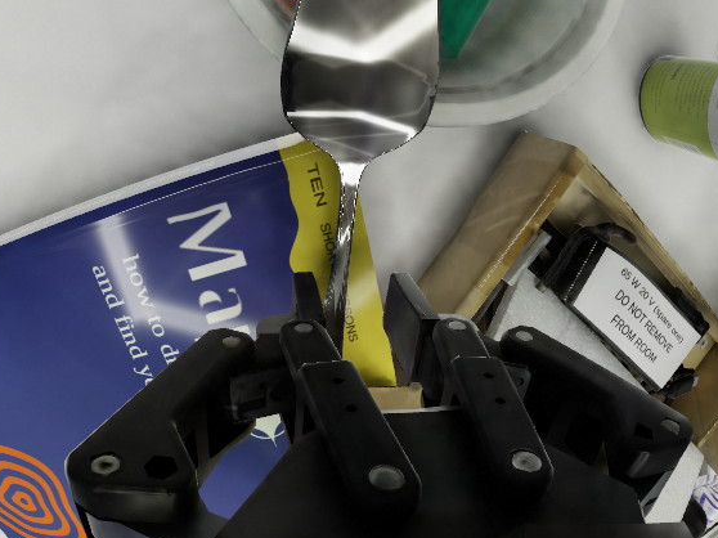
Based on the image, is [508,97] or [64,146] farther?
[64,146]

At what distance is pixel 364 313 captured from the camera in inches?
7.93

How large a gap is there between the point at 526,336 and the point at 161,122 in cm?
16.7

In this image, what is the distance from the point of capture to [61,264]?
168 mm

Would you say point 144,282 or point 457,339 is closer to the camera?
point 457,339

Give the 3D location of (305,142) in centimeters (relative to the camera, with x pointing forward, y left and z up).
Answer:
(17.2, 1.8, 4.4)

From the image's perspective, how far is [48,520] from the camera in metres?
0.215

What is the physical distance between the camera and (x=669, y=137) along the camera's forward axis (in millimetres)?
227

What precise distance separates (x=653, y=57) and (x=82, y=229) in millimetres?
292

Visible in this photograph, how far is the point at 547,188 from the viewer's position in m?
0.197

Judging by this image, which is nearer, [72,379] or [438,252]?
[72,379]

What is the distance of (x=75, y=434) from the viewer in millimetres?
198

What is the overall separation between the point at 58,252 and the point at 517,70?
184mm

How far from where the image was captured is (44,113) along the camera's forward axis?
18.4 cm

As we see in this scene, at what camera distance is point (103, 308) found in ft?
0.586

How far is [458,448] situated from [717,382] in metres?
0.336

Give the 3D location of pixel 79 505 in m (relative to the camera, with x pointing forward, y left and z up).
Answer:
(0.074, 0.050, -0.043)
